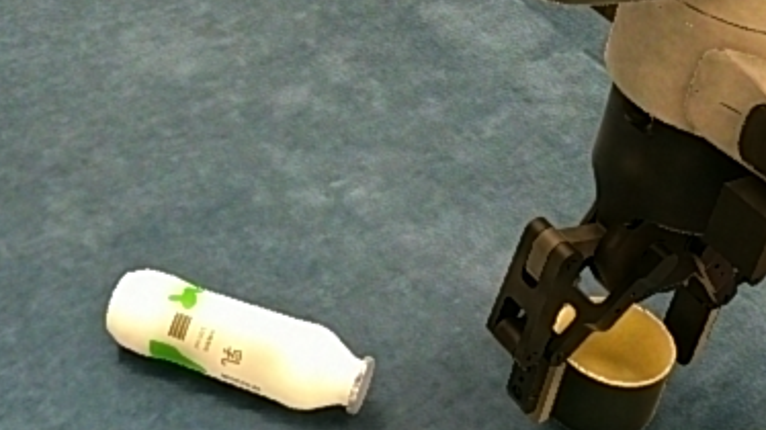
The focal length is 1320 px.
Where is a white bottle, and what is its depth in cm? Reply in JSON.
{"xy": [242, 353], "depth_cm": 57.7}
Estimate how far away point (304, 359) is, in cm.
57.3
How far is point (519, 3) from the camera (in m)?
0.91
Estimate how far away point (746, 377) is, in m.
0.66
